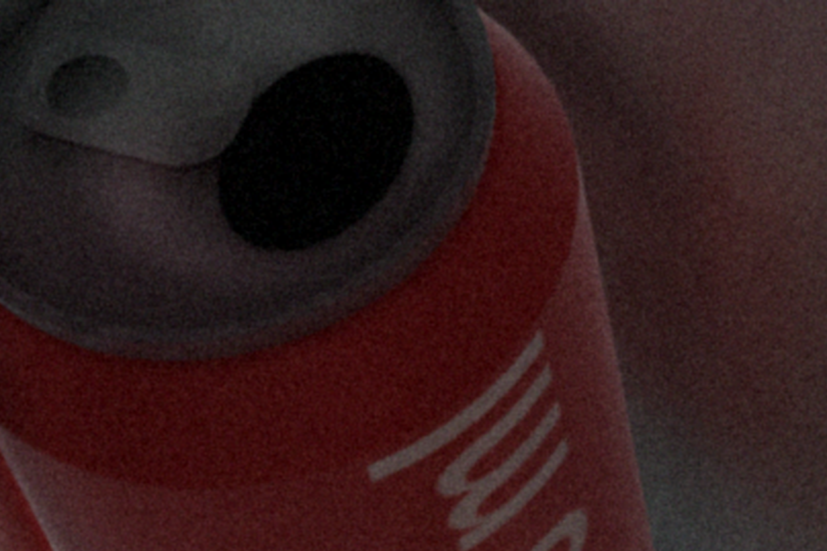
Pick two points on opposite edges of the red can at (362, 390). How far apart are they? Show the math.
Actual size ≈ 6.3 cm
Edge pixels: (6, 460), (614, 341)
Apparent size = √((614 - 6)² + (460 - 341)²) = 620 px
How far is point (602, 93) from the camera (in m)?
0.345
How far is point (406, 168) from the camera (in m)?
0.281
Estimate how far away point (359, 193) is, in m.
0.280
